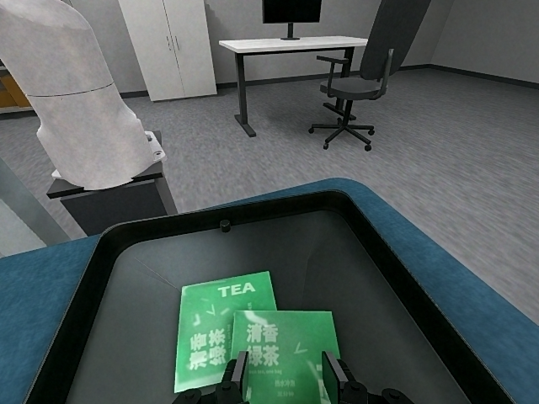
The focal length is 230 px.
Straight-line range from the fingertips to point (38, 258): 31.2 centimeters.
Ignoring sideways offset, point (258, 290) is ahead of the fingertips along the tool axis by 6.1 centimeters.
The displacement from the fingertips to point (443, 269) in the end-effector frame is 18.5 centimeters to the right, 5.5 centimeters up and 8.5 centimeters forward.
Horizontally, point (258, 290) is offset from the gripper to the left.
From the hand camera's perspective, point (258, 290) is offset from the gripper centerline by 3.8 centimeters up.
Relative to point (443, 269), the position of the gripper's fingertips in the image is lower.
